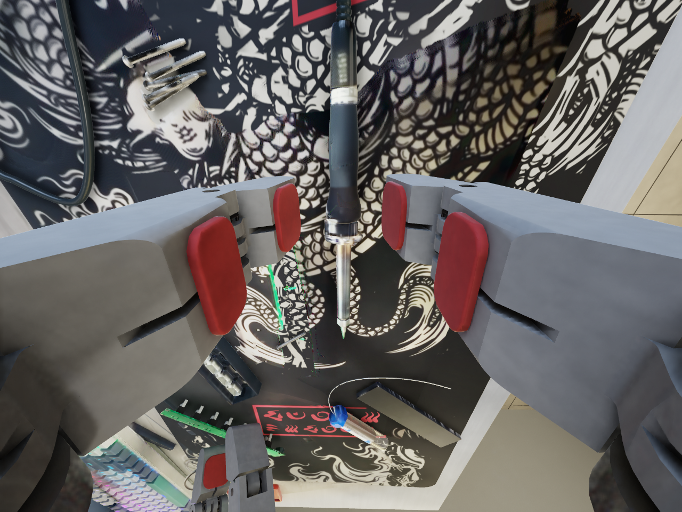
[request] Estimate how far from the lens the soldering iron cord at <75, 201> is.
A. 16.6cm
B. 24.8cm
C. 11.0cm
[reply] A
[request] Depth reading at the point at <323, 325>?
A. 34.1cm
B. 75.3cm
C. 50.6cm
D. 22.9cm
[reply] D
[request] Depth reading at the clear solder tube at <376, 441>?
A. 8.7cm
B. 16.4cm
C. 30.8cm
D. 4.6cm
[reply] C
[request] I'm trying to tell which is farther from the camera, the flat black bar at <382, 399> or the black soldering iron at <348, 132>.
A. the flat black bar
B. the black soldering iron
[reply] A
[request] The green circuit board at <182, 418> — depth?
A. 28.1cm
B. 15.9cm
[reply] A
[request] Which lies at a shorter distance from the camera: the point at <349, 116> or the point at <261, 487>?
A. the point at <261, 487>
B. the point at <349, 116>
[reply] B
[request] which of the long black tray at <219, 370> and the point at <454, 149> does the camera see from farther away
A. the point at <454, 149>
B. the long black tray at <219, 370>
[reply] B
